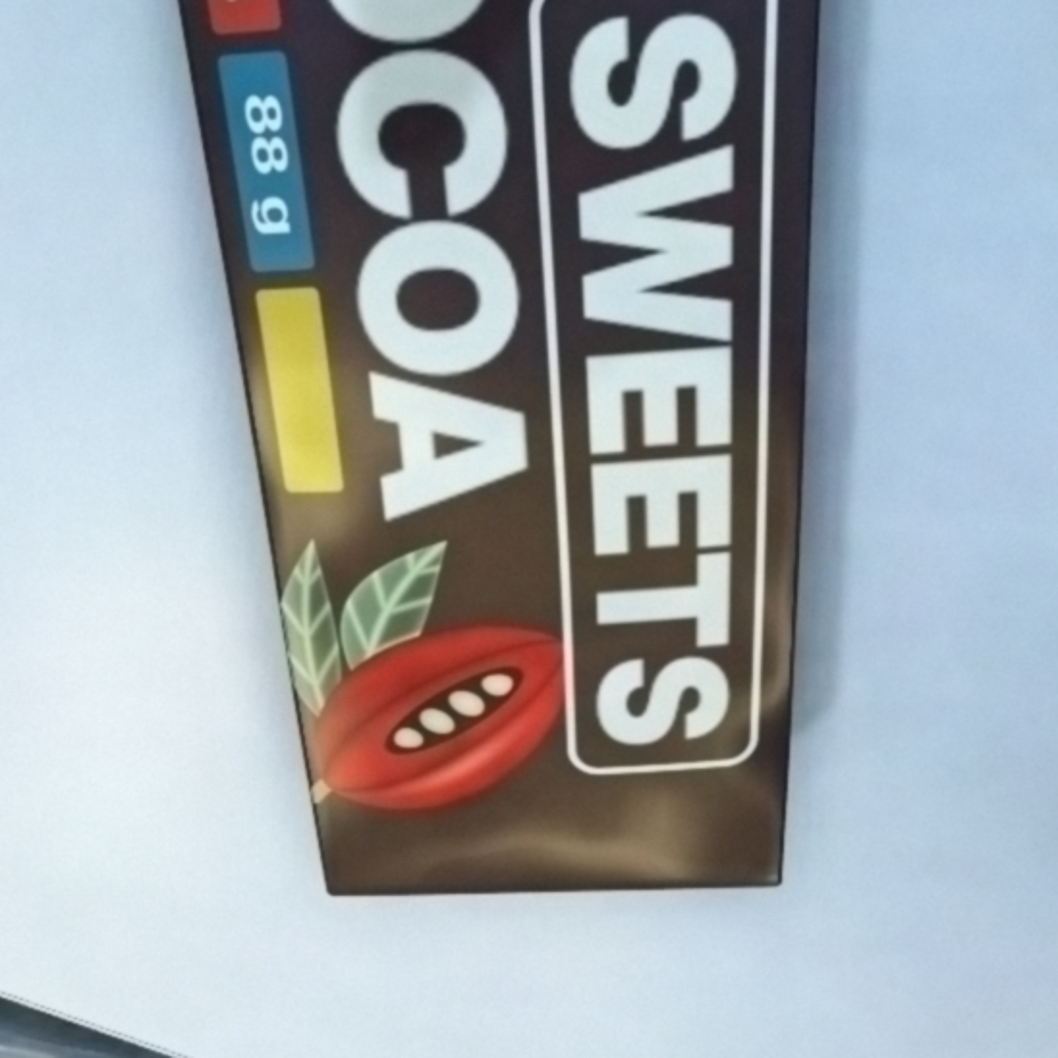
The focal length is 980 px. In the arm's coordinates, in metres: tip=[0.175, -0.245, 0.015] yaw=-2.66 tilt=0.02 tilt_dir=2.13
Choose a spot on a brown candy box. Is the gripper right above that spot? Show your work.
Brown candy box: at (528, 273)
Spot straight below the gripper: (578, 423)
Offset right in the image ≈ -0.006 m
Offset up in the image ≈ 0.017 m
Image right, in the arm's axes = (cos(yaw), sin(yaw)) = (cos(-2.66), sin(-2.66)) = (-0.886, -0.463)
Image up, in the arm's axes = (-sin(yaw), cos(yaw)) = (0.463, -0.886)
Move = offset right · image right + offset up · image up = -0.006 · (-0.886, -0.463) + 0.017 · (0.463, -0.886) = (0.013, -0.012) m
New position = tip + move = (0.175, -0.245) + (0.013, -0.012) = (0.188, -0.257) m
Length of the move = √(0.013² + (-0.012)²) = 0.018 m
Lined up (within 0.02 m)? 0.018 < 0.02, so yes
